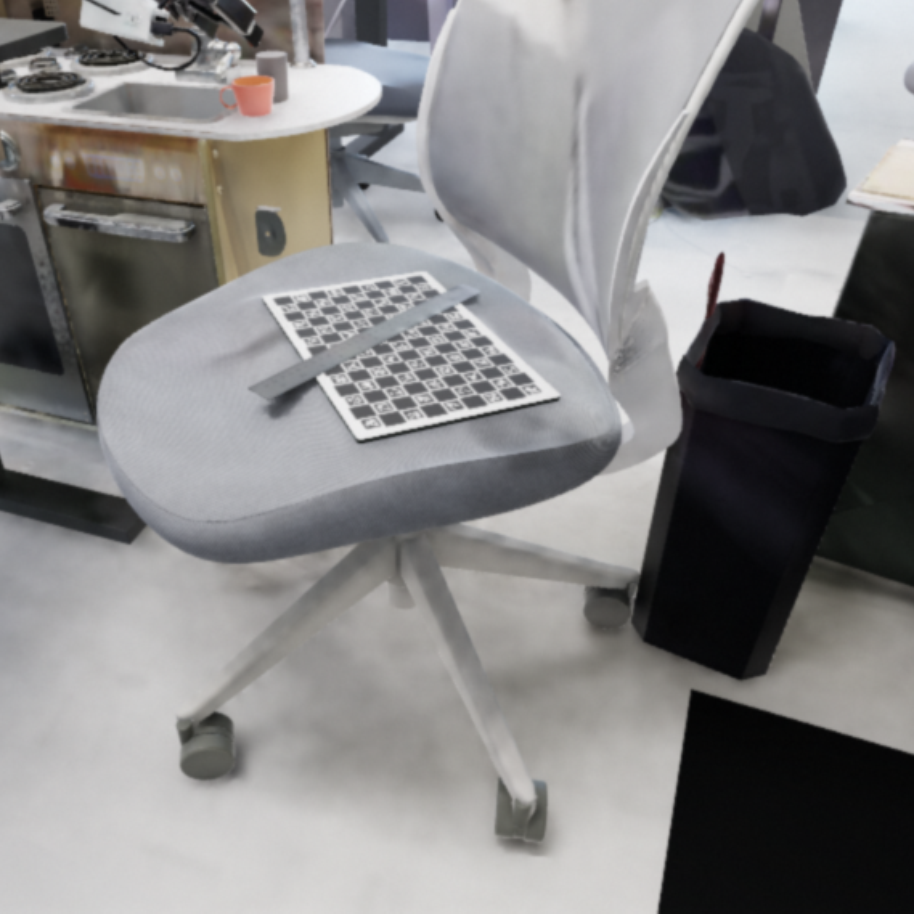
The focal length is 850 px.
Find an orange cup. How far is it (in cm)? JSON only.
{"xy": [252, 90], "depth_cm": 113.8}
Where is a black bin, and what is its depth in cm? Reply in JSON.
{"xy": [778, 397], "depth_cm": 86.1}
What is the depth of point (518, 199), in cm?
90.8
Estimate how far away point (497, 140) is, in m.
0.920
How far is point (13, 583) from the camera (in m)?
1.244
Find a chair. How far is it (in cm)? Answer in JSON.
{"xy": [625, 73], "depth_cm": 71.7}
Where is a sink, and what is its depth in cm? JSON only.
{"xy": [188, 106], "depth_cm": 131.9}
